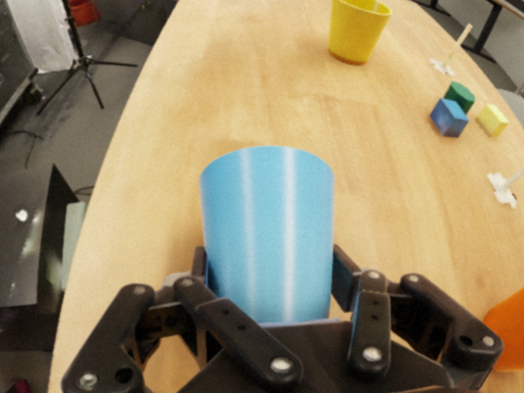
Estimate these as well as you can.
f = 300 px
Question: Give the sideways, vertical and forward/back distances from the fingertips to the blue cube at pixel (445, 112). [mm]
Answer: Right 230 mm, then up 108 mm, then forward 127 mm

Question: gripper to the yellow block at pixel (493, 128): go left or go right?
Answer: Right

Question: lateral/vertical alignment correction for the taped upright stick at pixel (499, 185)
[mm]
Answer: Right 289 mm, then up 37 mm

